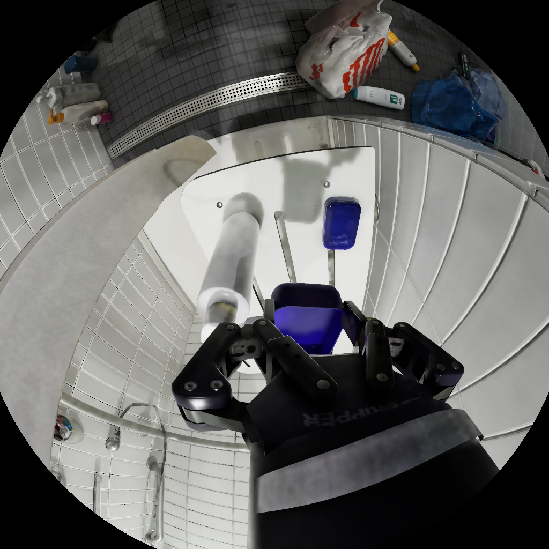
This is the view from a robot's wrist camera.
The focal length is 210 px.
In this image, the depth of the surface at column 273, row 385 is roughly 2.9 in.
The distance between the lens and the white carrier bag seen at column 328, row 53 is 12.6 in.
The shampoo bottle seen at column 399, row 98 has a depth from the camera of 17.8 in.
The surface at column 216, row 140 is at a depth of 25.0 in.
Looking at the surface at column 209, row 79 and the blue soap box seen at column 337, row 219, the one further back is the surface at column 209, row 79.
